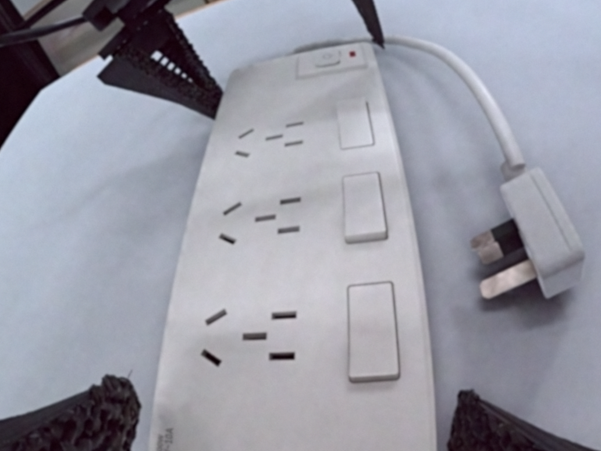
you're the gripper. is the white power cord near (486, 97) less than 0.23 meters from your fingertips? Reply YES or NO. YES
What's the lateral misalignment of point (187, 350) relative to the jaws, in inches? 1.4 inches left
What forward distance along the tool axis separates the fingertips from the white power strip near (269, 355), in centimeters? 1.5 centimeters
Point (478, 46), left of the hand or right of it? Right
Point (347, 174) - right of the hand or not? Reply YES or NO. YES
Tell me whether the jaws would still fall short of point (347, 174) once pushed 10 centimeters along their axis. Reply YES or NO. NO
